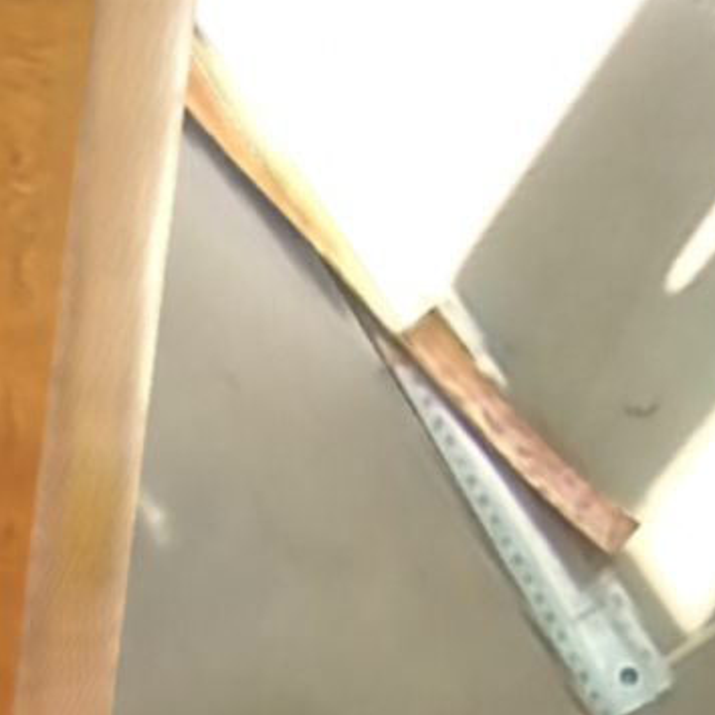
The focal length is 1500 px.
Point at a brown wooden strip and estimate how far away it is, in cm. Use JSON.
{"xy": [433, 330], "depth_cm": 65.3}
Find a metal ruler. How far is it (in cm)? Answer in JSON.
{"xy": [556, 586], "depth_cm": 66.1}
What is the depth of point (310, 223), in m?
0.653
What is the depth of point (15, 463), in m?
0.185
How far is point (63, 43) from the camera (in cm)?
18.3
